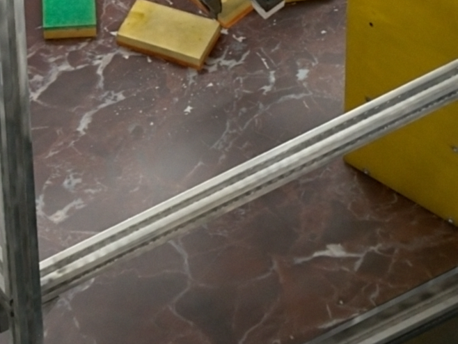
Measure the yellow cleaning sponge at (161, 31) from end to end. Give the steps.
Physical size ~ 12.0 cm
Edge pixels: (124, 20), (212, 47)
Apparent size = sqrt((212 - 124)**2 + (47 - 20)**2) = 92 px
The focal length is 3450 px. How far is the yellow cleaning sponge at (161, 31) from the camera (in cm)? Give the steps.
Depth = focal length * physical size / apparent size = 3450 * 12.0 / 92 = 450.0 cm
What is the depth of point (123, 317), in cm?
415.4
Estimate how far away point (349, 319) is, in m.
4.13
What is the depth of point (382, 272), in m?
4.18
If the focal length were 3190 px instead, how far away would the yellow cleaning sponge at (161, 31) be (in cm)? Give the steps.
Depth = focal length * physical size / apparent size = 3190 * 12.0 / 92 = 416.1 cm
